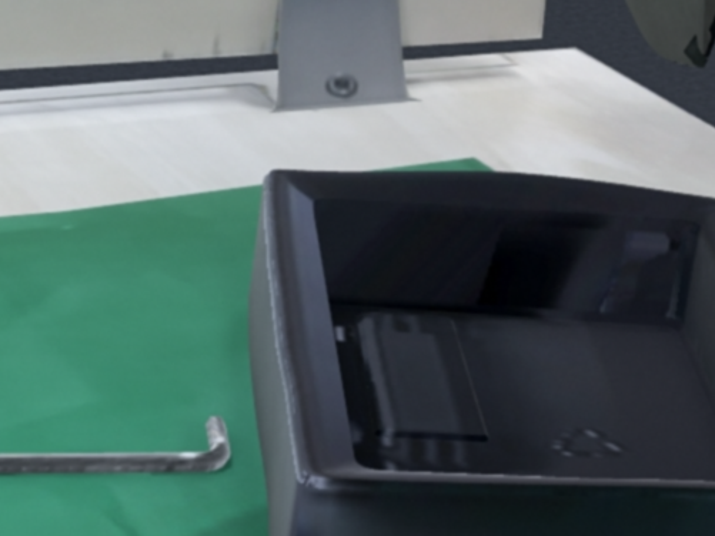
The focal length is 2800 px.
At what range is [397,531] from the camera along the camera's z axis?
532mm

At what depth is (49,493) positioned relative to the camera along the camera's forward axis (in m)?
0.595

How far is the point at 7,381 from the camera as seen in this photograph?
649mm

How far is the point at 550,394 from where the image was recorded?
2.148ft

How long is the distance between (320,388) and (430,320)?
4.68 inches

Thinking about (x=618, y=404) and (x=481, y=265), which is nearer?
(x=618, y=404)

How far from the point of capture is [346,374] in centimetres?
65.3

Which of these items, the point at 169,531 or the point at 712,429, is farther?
the point at 712,429

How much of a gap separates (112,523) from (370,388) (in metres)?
0.087

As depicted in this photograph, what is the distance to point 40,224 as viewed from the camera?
748 millimetres

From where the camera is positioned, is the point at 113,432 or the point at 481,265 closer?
the point at 113,432

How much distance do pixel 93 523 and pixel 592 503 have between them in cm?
11.1

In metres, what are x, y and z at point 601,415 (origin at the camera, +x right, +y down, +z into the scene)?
(0.056, 0.034, 0.646)

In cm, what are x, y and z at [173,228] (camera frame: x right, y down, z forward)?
(-4.9, -1.1, 75.1)

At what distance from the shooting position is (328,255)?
691 millimetres

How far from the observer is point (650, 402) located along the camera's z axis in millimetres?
656

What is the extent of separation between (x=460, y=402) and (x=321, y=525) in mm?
116
